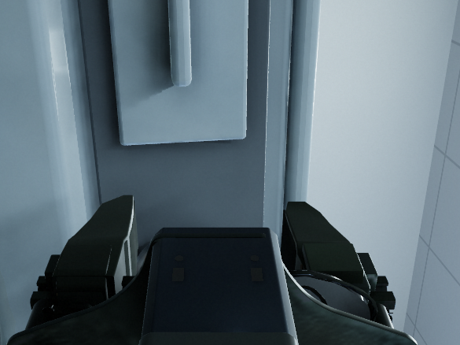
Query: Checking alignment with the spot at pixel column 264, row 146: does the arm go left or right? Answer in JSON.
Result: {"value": "right"}
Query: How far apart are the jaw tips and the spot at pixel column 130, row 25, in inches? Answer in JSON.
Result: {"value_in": 2.9}
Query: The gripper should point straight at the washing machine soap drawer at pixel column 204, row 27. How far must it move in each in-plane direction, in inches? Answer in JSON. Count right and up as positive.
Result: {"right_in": -0.1, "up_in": 2.2}
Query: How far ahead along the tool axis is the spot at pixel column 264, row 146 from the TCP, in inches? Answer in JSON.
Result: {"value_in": 1.7}
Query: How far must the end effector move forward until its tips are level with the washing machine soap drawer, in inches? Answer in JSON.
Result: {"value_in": 1.5}
